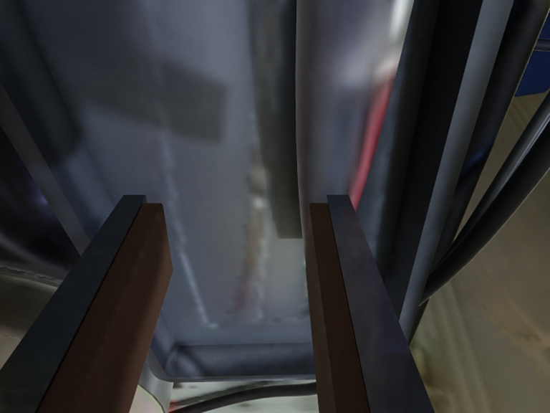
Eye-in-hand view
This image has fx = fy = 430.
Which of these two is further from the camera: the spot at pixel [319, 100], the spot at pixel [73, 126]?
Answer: The spot at pixel [73, 126].
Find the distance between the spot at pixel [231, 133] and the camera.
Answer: Around 10.4cm.
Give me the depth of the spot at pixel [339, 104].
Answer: Roughly 7.5cm from the viewpoint.
